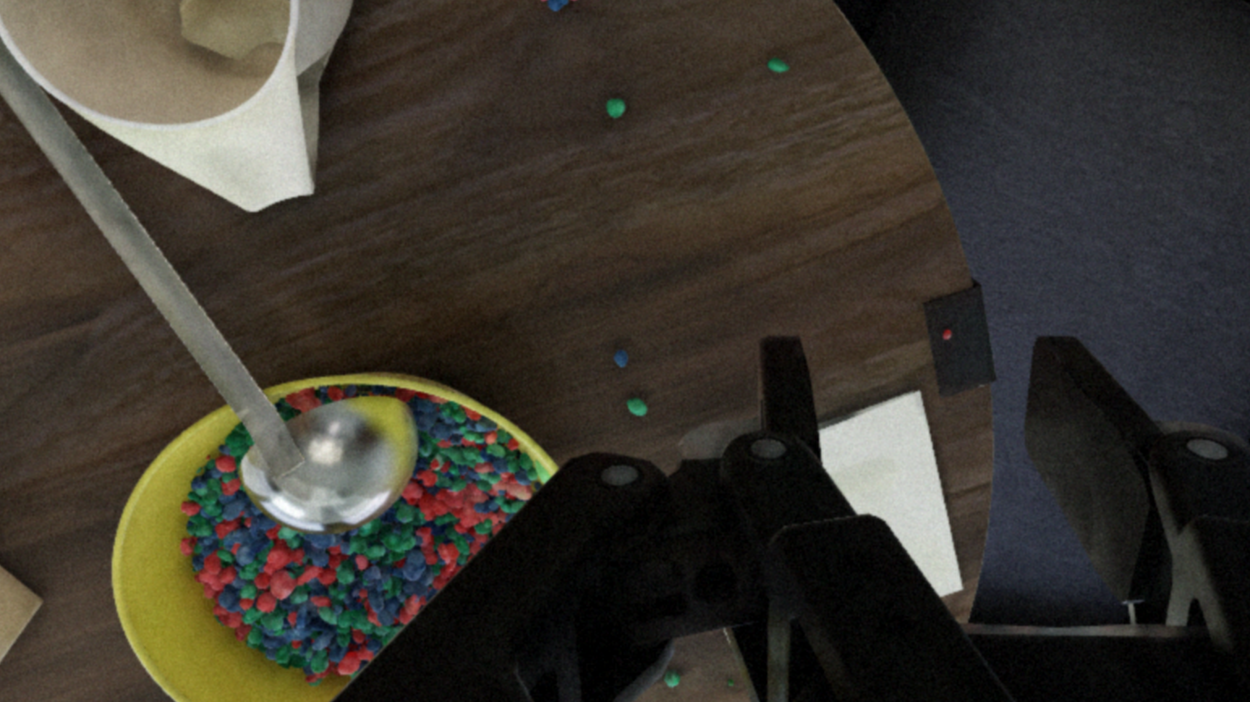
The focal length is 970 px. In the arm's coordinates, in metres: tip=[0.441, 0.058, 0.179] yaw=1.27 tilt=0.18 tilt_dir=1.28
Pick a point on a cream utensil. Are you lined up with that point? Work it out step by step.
Cream utensil: pixel (222, 26)
Spot straight below the gripper: (690, 116)
Error right in the picture: about -0.170 m
Error up in the picture: about 0.042 m
Picture right, in the arm's axes = (cos(yaw), sin(yaw)) = (cos(1.27), sin(1.27)) = (0.296, 0.955)
Picture up, in the arm's axes = (-sin(yaw), cos(yaw)) = (-0.955, 0.296)
Move = error right * picture right + error up * picture up = -0.170 * (0.296, 0.955) + 0.042 * (-0.955, 0.296) = (-0.090, -0.150) m
New position = tip + move = (0.441, 0.058) + (-0.090, -0.150) = (0.351, -0.092) m
Distance to move = sqrt((-0.090)^2 + (-0.150)^2) = 0.175 m
Lined up (within 0.02 m)? 0.175 >= 0.02, so no
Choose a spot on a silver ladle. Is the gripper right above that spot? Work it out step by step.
Silver ladle: pixel (331, 473)
Spot straight below the gripper: (690, 116)
Error right in the picture: about -0.140 m
Error up in the picture: about -0.103 m
Picture right, in the arm's axes = (cos(yaw), sin(yaw)) = (cos(1.27), sin(1.27)) = (0.296, 0.955)
Picture up, in the arm's axes = (-sin(yaw), cos(yaw)) = (-0.955, 0.296)
Move = error right * picture right + error up * picture up = -0.140 * (0.296, 0.955) + (-0.103) * (-0.955, 0.296) = (0.057, -0.164) m
New position = tip + move = (0.441, 0.058) + (0.057, -0.164) = (0.498, -0.106) m
Distance to move = sqrt(0.057^2 + (-0.164)^2) = 0.174 m
Lined up (within 0.02 m)? 0.174 >= 0.02, so no
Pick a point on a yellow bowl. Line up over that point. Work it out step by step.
Yellow bowl: pixel (143, 545)
Spot straight below the gripper: (690, 116)
Error right in the picture: about -0.217 m
Error up in the picture: about -0.142 m
Picture right, in the arm's axes = (cos(yaw), sin(yaw)) = (cos(1.27), sin(1.27)) = (0.296, 0.955)
Picture up, in the arm's axes = (-sin(yaw), cos(yaw)) = (-0.955, 0.296)
Move = error right * picture right + error up * picture up = -0.217 * (0.296, 0.955) + (-0.142) * (-0.955, 0.296) = (0.071, -0.249) m
New position = tip + move = (0.441, 0.058) + (0.071, -0.249) = (0.512, -0.191) m
Distance to move = sqrt(0.071^2 + (-0.249)^2) = 0.259 m
Lined up before the move (within 0.02 m)? 0.259 >= 0.02, so no
